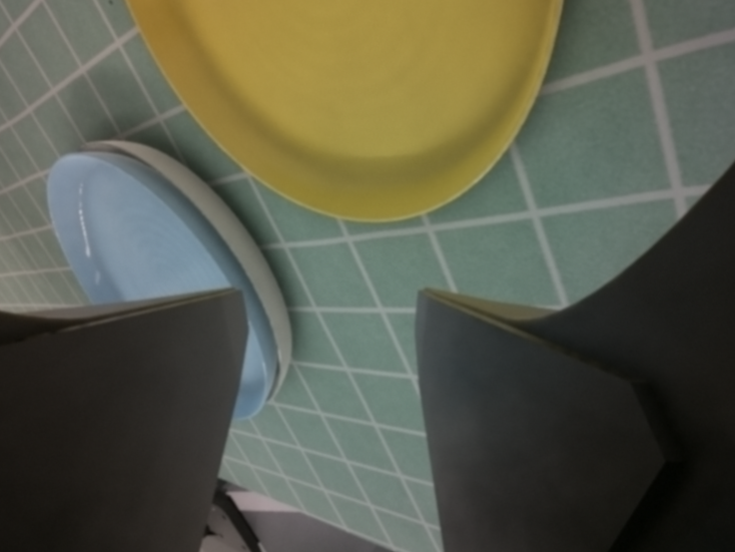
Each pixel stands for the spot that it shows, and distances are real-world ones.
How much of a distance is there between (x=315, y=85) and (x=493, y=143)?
7.8 cm

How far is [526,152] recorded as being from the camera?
200mm

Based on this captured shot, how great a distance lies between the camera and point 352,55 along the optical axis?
21.7 centimetres

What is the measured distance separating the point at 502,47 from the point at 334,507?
36.4 cm

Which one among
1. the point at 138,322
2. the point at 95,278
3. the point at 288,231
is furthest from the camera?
the point at 95,278

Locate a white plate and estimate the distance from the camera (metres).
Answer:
(234, 232), 0.312 metres

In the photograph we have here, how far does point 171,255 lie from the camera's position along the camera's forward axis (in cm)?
36.2

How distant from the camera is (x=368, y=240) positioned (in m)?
0.27

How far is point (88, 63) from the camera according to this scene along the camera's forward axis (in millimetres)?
335

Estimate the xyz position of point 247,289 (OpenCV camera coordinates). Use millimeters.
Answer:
(-59, 6, 315)

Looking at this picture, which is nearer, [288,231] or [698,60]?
[698,60]

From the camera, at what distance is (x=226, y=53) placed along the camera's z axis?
25.7 cm

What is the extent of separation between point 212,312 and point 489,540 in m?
0.05

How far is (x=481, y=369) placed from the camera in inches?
2.58

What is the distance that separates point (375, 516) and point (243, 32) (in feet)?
1.03

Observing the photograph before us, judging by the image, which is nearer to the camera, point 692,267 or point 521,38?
point 692,267

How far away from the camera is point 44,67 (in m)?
0.37

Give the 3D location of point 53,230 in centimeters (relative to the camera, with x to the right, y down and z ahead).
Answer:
(-25.2, -3.6, 50.9)
